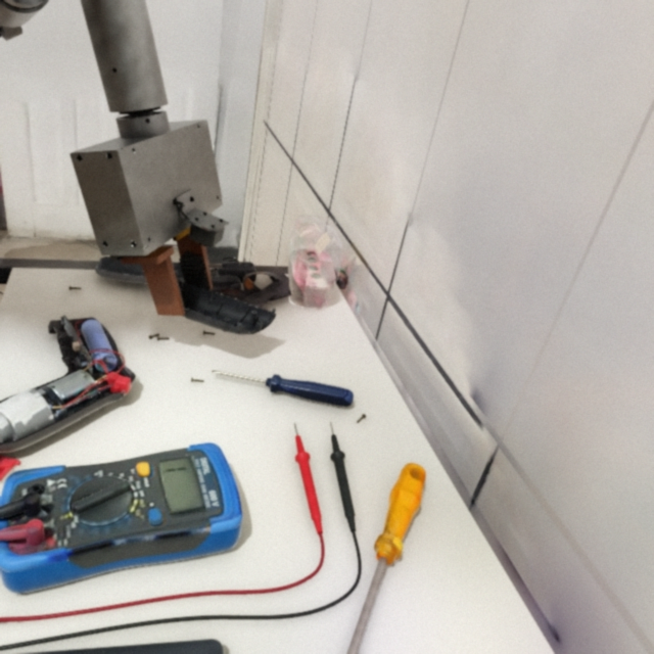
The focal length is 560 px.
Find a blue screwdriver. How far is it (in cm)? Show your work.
Pixel: (330, 394)
Opposite edges: (212, 370), (353, 399)
Apparent span = sqrt((353 - 212)^2 + (399 - 370)^2) = 144 px
Real span: about 13.5 cm
Distance = focal length * real span / apparent span = 560 * 13.5 / 144 = 52.5 cm
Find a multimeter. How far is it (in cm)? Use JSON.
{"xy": [87, 536], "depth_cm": 33.9}
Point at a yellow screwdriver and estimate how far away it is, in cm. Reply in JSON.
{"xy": [399, 520], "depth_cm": 40.6}
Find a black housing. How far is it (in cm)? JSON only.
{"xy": [253, 322], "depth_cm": 55.3}
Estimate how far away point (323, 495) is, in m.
0.44
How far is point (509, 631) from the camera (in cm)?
37.0
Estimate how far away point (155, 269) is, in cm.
50.0
